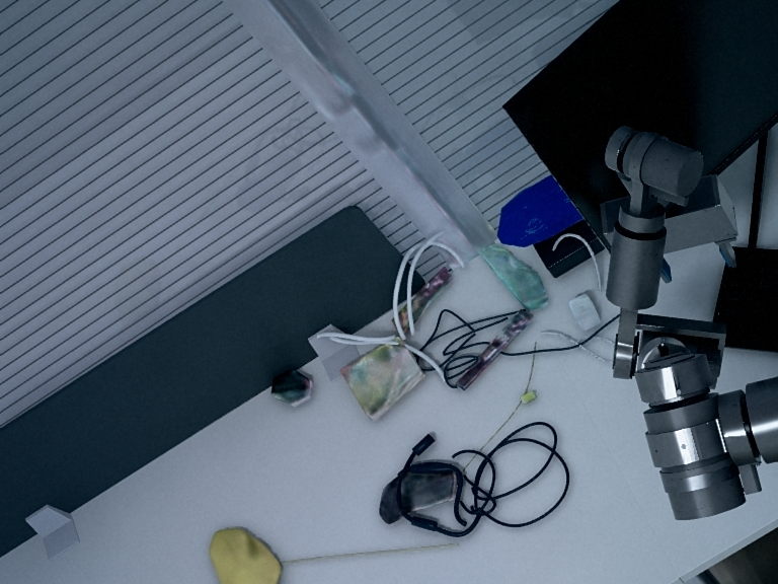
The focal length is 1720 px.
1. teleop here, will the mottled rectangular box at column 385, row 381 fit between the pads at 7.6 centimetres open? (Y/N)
N
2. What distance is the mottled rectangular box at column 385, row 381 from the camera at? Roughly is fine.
241 centimetres
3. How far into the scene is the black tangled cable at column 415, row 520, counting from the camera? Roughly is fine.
230 centimetres
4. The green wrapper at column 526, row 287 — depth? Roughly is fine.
240 centimetres
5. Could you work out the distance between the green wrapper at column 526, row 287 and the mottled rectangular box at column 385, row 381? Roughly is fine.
24 centimetres
